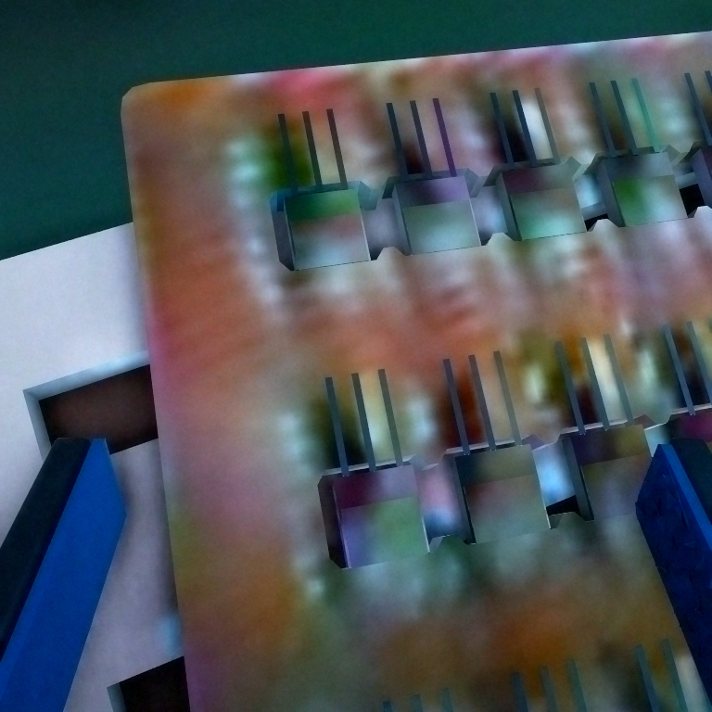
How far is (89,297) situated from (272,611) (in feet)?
0.251

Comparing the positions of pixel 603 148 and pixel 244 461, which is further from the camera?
pixel 603 148

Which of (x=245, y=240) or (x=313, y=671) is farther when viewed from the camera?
(x=245, y=240)

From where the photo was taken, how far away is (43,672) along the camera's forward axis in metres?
0.102

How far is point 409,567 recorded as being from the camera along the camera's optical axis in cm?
13.8

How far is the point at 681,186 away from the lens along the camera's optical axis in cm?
19.0

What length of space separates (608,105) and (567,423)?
78 millimetres

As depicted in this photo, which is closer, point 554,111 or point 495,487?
point 495,487

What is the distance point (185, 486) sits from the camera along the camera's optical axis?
0.453 feet

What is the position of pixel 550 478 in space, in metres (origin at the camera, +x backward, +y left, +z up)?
(-0.157, -0.042, -0.026)

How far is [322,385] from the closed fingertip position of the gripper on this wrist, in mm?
24

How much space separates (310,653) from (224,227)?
3.39 inches

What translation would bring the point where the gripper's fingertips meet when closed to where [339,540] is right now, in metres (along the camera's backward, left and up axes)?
(-0.016, 0.008, -0.016)

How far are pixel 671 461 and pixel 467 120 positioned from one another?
3.47 inches

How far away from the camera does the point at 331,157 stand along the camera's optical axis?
160 millimetres

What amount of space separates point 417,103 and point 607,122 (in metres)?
0.045

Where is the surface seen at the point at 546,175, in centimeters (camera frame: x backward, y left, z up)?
(-16.5, -4.3, 4.1)

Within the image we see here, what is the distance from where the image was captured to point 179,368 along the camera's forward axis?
14.4 cm

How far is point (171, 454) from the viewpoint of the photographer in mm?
139

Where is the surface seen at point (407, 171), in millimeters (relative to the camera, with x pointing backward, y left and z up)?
(-161, -11, 41)

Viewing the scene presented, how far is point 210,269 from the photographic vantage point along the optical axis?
0.150m

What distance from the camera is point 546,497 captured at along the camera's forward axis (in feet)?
0.510

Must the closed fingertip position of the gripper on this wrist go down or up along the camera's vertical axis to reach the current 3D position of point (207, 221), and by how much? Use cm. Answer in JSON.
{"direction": "up", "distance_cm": 5.1}

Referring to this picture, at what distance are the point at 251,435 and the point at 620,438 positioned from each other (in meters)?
0.075

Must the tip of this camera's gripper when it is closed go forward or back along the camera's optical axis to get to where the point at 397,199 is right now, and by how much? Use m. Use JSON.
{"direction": "forward", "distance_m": 0.027}
